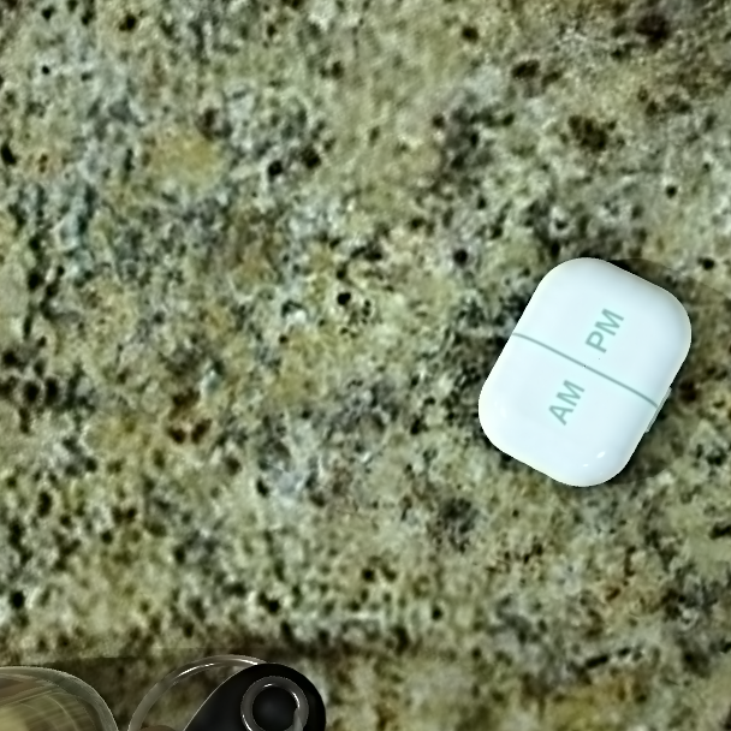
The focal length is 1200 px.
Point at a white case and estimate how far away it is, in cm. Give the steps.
Position in the image: (613, 357)
Opposite edges: (533, 467), (638, 276)
Size in pixels = √((638 − 533)² + (467 − 276)²) = 218 px
Physical size ≈ 5.9 cm
Depth = focal length × physical size ÷ size in pixels = 1200 × 5.9 ÷ 218 = 32.5 cm
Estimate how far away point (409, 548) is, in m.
0.352
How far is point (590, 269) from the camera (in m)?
0.329
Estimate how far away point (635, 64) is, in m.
0.352
